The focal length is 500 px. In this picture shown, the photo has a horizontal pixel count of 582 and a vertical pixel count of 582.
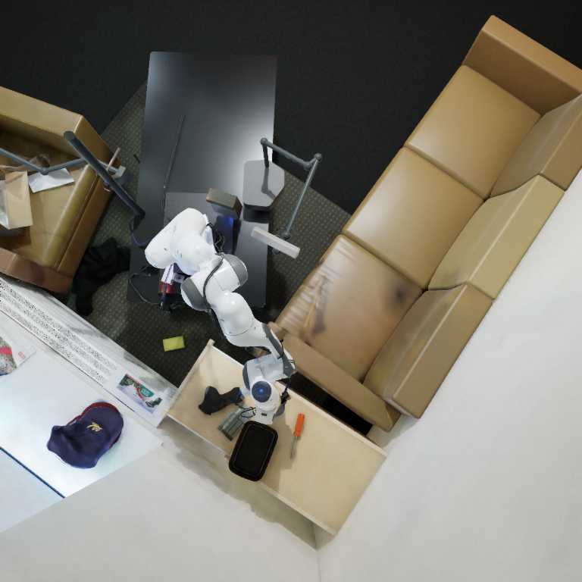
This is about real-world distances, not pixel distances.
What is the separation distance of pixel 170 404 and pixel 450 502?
126.8cm

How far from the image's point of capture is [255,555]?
1.63 metres

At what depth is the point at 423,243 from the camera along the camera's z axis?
251.1cm

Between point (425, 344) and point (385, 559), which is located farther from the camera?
point (425, 344)

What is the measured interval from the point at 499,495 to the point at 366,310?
1409 mm

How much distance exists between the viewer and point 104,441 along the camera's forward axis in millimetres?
1943

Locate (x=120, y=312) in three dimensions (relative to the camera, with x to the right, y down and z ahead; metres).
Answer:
(-0.996, 0.126, 2.922)

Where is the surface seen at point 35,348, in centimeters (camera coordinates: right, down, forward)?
(-107.6, 24.4, 211.0)

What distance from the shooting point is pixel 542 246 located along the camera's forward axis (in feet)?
6.41

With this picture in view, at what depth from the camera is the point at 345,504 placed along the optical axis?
2042 millimetres

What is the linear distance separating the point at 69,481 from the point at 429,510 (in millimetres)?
1441

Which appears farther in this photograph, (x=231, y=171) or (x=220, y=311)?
(x=231, y=171)

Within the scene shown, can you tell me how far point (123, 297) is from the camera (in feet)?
9.63

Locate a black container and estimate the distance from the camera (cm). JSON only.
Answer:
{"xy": [248, 462], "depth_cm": 206.5}

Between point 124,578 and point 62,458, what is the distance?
3.273ft

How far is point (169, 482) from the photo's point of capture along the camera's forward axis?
5.649ft

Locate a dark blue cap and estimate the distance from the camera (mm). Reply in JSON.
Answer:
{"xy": [90, 438], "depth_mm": 1926}

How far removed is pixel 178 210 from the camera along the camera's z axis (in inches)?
87.75

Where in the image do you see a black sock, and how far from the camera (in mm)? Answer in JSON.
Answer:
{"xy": [214, 399], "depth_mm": 2085}
